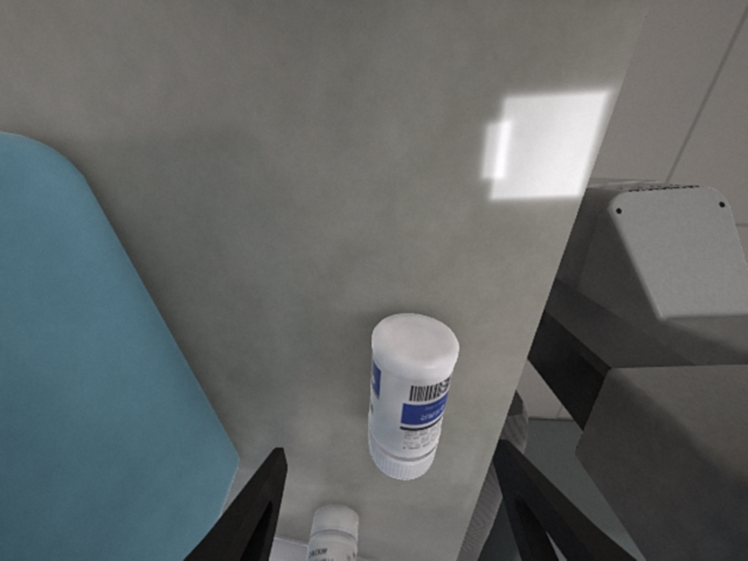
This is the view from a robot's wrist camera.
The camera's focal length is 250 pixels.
Depth of the white pill bottle at (406, 386) from the viewer?
Answer: 11.6 centimetres
Width of the white pill bottle at (406, 386) please.
Answer: 4.1 centimetres
longest dimension the white pill bottle at (406, 386)
Answer: 8.3 centimetres
